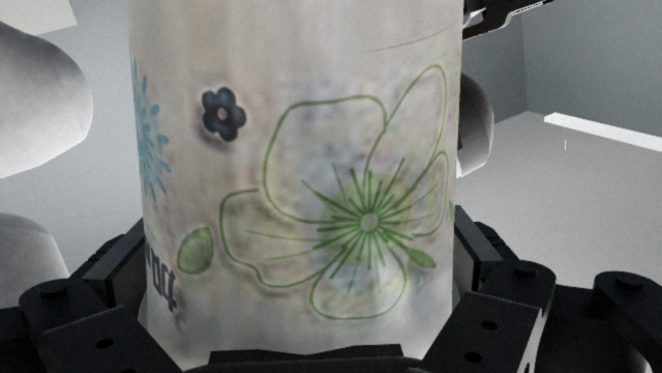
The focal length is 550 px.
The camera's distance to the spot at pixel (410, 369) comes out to 71 millimeters.
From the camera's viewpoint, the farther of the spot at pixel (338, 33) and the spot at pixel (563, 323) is the spot at pixel (563, 323).
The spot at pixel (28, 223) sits 413 millimeters from the camera.
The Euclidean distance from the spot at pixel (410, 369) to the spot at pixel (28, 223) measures 416 millimeters.
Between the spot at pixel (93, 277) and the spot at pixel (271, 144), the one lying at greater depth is the spot at pixel (93, 277).
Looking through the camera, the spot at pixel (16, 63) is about 428 millimeters away.
